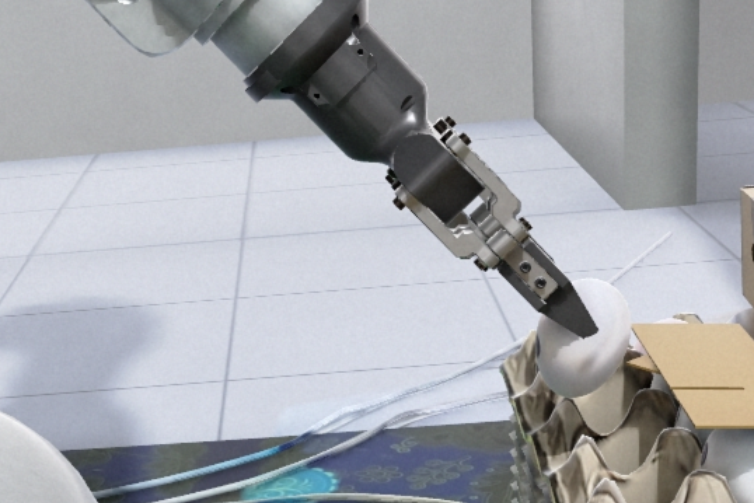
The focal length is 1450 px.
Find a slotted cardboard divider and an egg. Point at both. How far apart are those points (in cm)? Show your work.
Slotted cardboard divider: at (714, 374), depth ≈ 68.2 cm
Egg: at (573, 373), depth ≈ 68.2 cm
Difference in the image plane ≈ 6.6 cm
Depth difference = 68.2 − 68.2 = 0.0 cm
Straight-line distance = √(difference in the image plane² + depth difference²) = √(6.6² + 0.0²) = 6.6 cm
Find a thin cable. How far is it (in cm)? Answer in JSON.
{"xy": [279, 447], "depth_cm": 127.3}
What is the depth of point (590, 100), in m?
2.213
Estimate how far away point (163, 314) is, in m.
1.740
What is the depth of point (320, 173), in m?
2.460
